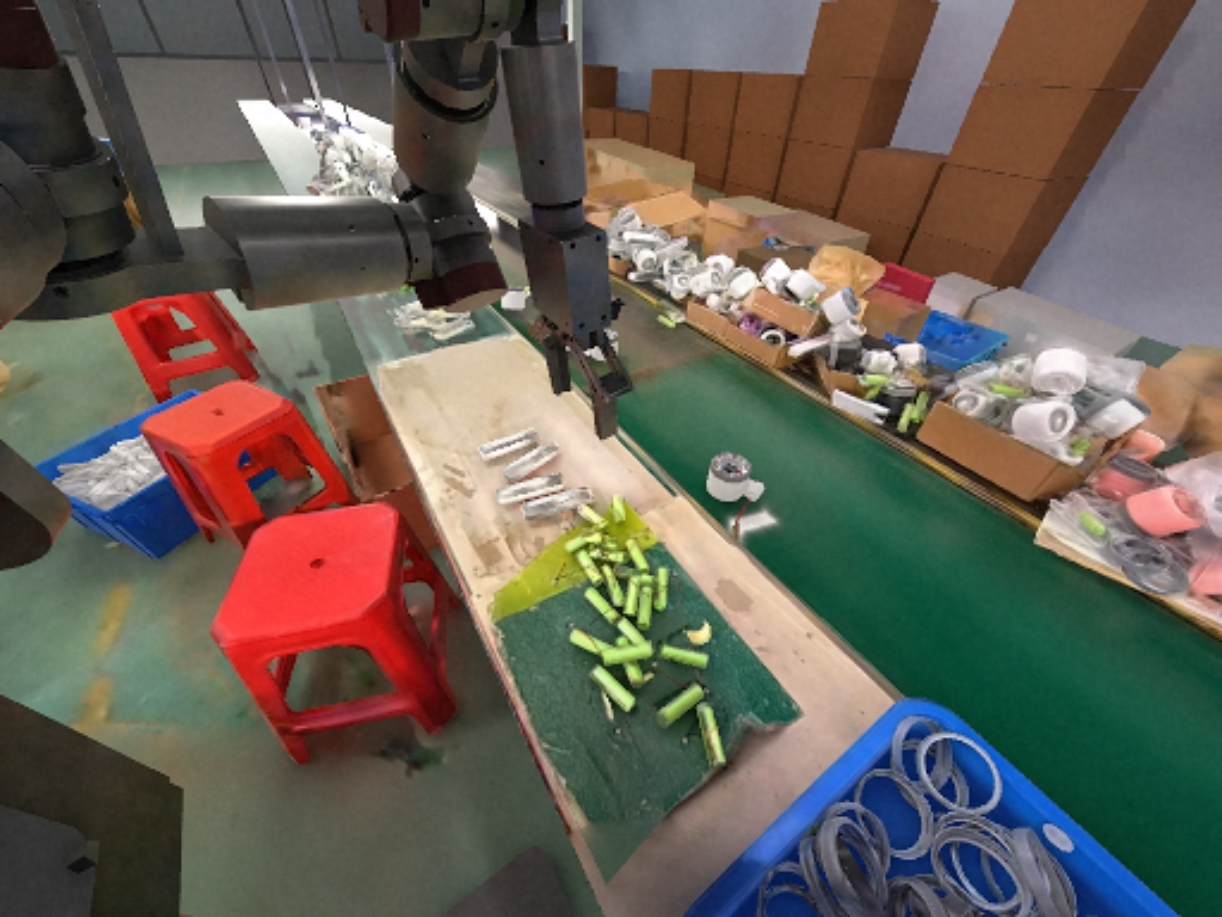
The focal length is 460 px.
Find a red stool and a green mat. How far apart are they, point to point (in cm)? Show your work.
Red stool: pixel (301, 602), depth ~ 84.3 cm
Green mat: pixel (597, 789), depth ~ 40.9 cm
Difference across the image ~ 55.7 cm
Depth difference = 84.3 - 40.9 = 43.4 cm
Total distance = sqrt(difference across the image**2 + depth difference**2) = sqrt(55.7**2 + 43.4**2) = 70.6 cm
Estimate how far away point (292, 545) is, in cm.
93.7
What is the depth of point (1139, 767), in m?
0.443
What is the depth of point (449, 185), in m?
0.419
